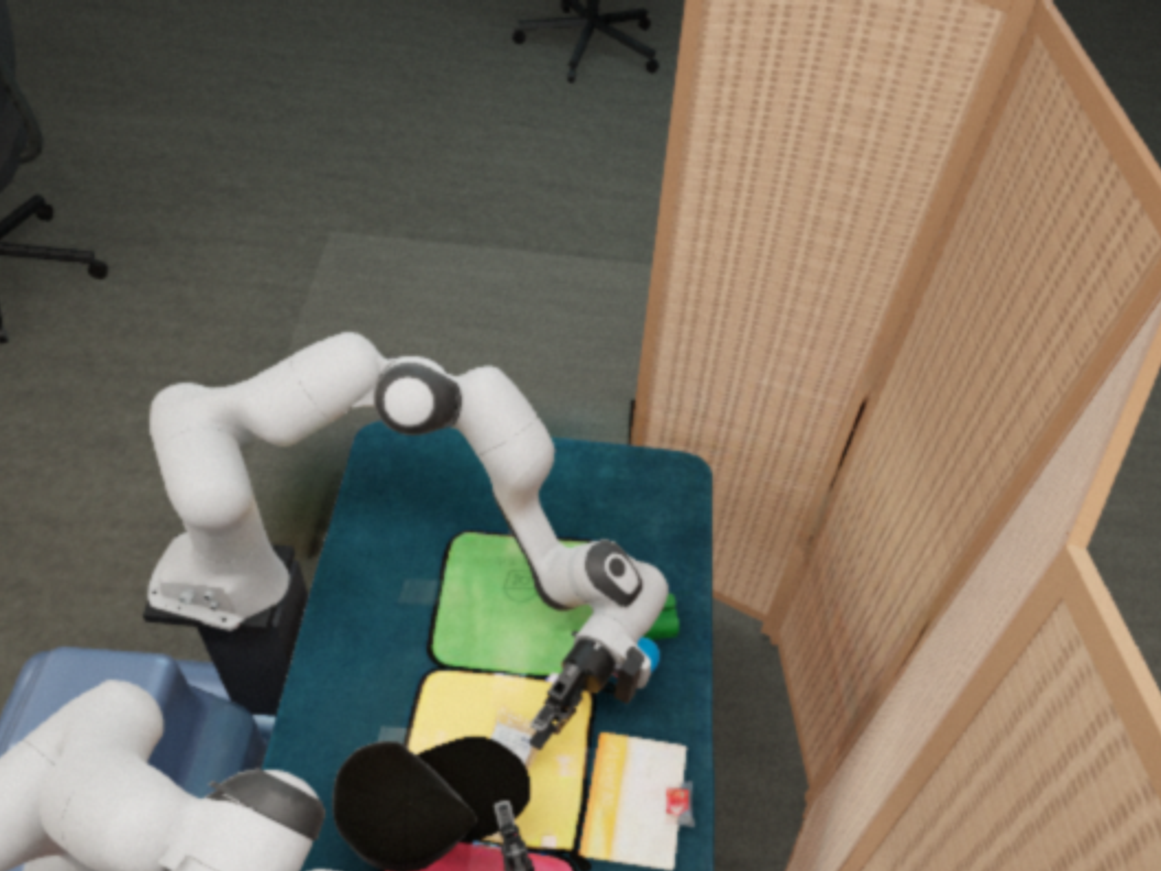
Seen from the camera, the black cap lies at a depth of 1.38 m.
Measured along its longest side, the black cap is about 0.27 m.
